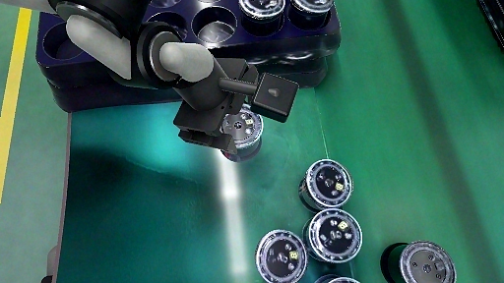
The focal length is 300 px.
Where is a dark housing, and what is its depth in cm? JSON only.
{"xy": [341, 227], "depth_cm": 41.2}
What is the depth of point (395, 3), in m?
0.65
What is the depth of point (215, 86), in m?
0.33
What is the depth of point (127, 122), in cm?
54.7
